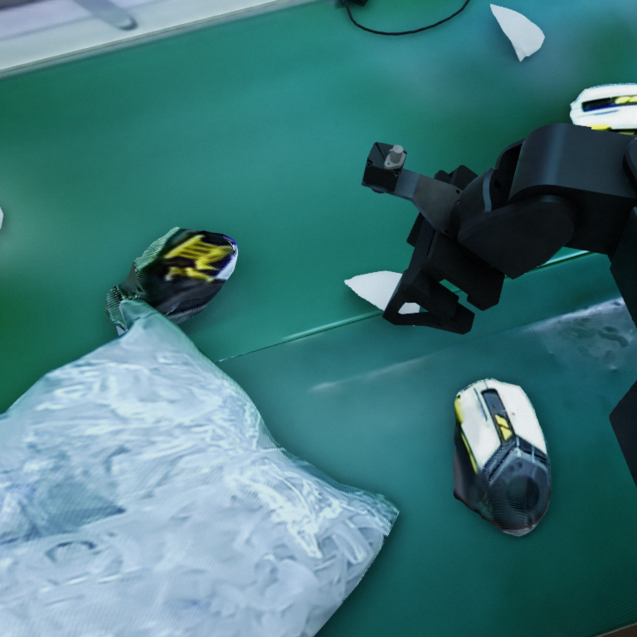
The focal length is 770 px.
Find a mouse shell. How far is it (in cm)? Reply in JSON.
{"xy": [174, 281], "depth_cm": 68.0}
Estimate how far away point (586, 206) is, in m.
0.493
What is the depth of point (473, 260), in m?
0.574
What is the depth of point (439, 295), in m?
0.579
